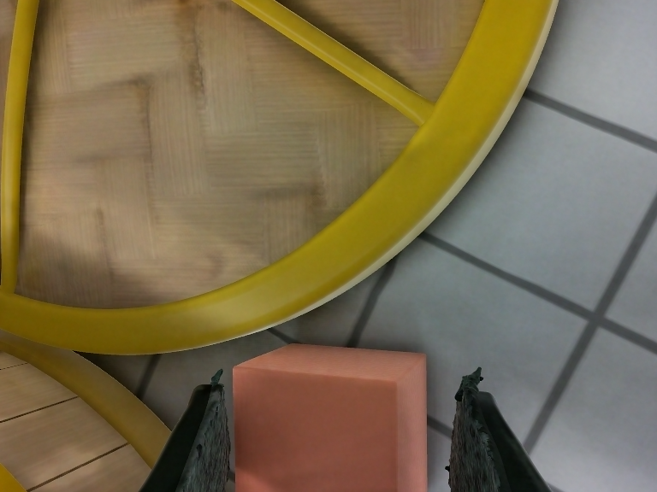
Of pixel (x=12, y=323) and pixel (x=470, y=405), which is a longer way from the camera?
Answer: pixel (x=12, y=323)
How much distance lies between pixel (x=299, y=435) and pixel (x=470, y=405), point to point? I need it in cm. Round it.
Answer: 4
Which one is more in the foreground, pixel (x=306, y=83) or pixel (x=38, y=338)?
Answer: pixel (x=306, y=83)
